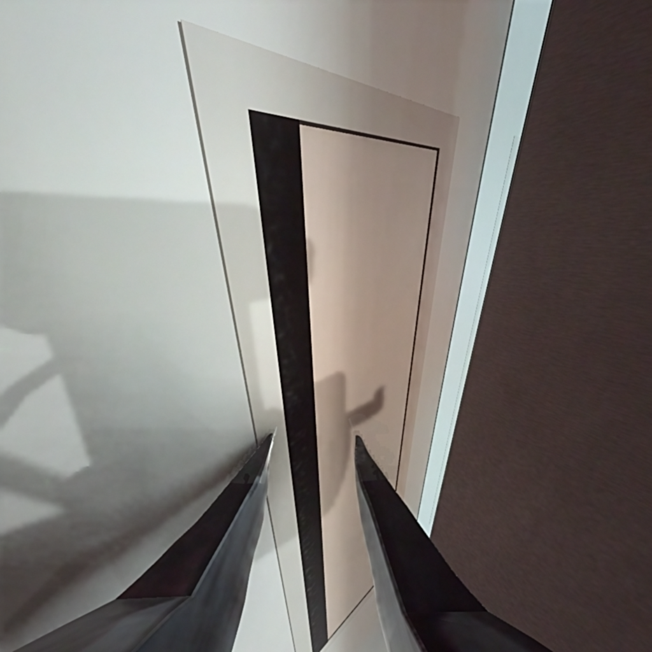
Along the tool axis, the point at (x=582, y=379) sits beyond the tool tip by 1.2 inches.
Looking at the point at (x=253, y=193) and the point at (x=464, y=27), the one closer to the robot's fingers is the point at (x=253, y=193).
Centering the claw on the point at (x=582, y=379) means moving it 5.3 inches to the right and 0.4 inches up.
